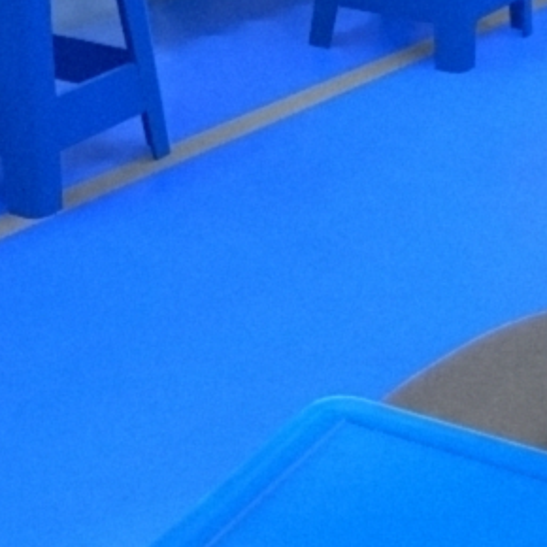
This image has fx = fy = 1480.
How much larger is the depth of point 21,461 than that of point 430,444? Use cm. Round it. Write numbers in words.

eighty-two centimetres

In three-dimensional space, how far apart are point 430,444 and point 8,459? Use cm. Round it. Write numbers in words.

ninety-one centimetres

Nearer to camera: point 366,248, or point 8,459?

point 8,459

Find the depth of point 65,408. Use cm. Round it. Write numbers in words.

one hundred sixty-four centimetres

Camera distance of point 395,349? Use cm. Round it. Write numbers in words.

one hundred seventy-seven centimetres

Distance of point 336,351 from the lens? Use cm. Round it. Write numbers in words.

one hundred seventy-six centimetres

how far between point 336,351 and point 21,461
Use cm. Round it. Write numbers in words.

forty-two centimetres

